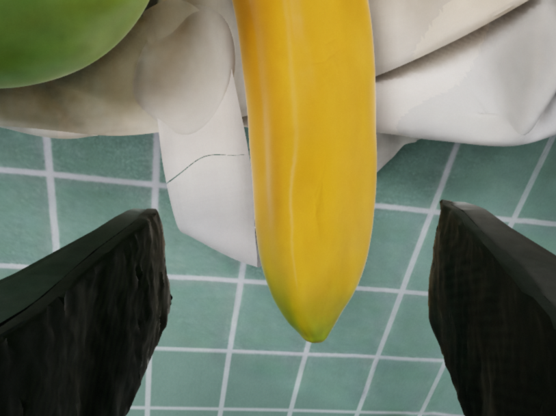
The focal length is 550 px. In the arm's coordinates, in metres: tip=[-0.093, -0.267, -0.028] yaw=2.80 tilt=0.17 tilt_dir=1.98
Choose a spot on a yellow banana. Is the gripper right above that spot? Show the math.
Yellow banana: at (285, 51)
Going straight down, the gripper lands at: (285, 193)
Error right in the picture: about 0.002 m
Error up in the picture: about 0.030 m
Picture right, in the arm's axes = (cos(yaw), sin(yaw)) = (cos(2.80), sin(2.80)) = (-0.942, 0.335)
Picture up, in the arm's axes = (-sin(yaw), cos(yaw)) = (-0.335, -0.942)
Move = error right * picture right + error up * picture up = 0.002 * (-0.942, 0.335) + 0.030 * (-0.335, -0.942) = (-0.012, -0.028) m
Goal = tip + move = (-0.093, -0.267) + (-0.012, -0.028) = (-0.105, -0.295) m
Distance to move = sqrt((-0.012)^2 + (-0.028)^2) = 0.030 m
Lined up (within 0.02 m)? 0.030 >= 0.02, so no
